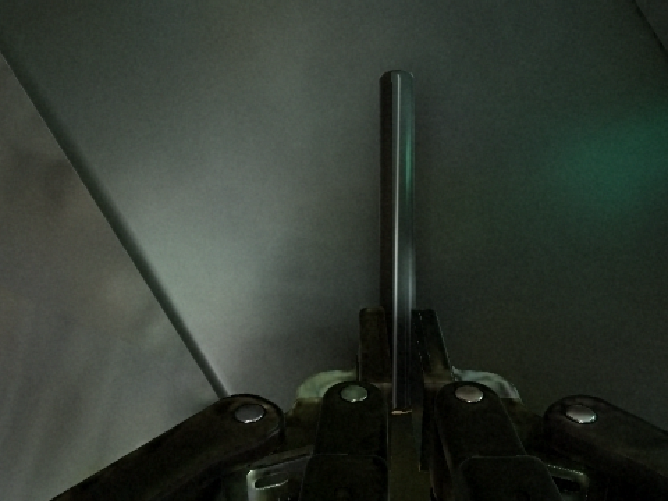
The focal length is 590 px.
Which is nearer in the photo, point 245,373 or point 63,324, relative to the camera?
point 245,373

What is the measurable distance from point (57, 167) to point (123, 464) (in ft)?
3.59

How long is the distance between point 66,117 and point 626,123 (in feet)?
0.55

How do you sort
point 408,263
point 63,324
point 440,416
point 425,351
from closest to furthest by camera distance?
point 440,416
point 425,351
point 408,263
point 63,324

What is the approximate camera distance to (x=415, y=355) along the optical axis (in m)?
0.13

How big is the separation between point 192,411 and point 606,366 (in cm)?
95.5

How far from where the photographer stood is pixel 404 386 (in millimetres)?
145

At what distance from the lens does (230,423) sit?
0.10 m

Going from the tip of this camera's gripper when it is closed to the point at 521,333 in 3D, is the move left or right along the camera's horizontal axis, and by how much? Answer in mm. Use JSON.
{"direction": "right", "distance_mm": 39}

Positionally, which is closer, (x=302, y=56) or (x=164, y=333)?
(x=302, y=56)

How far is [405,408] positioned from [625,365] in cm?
7.4

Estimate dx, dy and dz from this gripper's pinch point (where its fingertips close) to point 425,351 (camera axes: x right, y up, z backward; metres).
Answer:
(0.003, 0.002, 0.028)

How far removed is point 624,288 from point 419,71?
0.297 feet

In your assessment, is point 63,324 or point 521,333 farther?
point 63,324

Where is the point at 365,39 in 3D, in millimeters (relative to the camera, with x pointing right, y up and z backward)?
(9, 63, -176)

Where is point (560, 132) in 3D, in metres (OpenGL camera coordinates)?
(0.070, 0.036, -0.179)

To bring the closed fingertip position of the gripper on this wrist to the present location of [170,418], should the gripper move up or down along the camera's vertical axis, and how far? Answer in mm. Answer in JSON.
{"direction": "down", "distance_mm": 266}

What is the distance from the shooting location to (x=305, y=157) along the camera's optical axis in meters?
0.17

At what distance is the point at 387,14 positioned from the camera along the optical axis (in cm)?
17.8

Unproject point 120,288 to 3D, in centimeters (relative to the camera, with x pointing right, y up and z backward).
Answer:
(-37.4, -6.7, -105.1)

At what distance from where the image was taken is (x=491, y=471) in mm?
79

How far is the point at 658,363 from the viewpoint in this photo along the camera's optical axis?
0.566 ft

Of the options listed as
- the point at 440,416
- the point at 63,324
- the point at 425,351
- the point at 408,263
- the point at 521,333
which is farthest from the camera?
the point at 63,324

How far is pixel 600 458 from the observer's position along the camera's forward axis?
9.0 centimetres

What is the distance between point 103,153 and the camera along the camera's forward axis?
16.5 cm

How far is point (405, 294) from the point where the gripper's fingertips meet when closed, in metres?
0.01

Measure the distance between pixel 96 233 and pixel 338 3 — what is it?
97.8 centimetres
